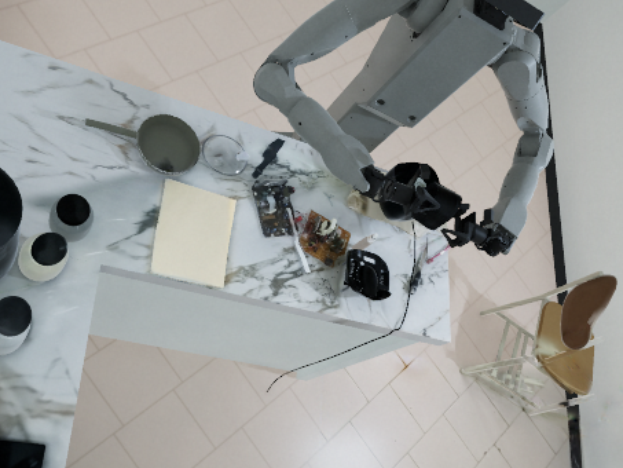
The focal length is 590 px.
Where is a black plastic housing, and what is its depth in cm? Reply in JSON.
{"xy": [451, 207], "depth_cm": 173.9}
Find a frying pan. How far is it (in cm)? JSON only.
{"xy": [179, 154], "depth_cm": 182.7}
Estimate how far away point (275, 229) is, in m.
1.880
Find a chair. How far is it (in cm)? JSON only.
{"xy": [571, 343], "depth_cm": 273.4}
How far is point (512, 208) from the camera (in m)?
1.893
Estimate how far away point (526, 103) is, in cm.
184.1
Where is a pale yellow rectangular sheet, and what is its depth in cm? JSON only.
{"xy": [191, 212], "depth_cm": 178.5}
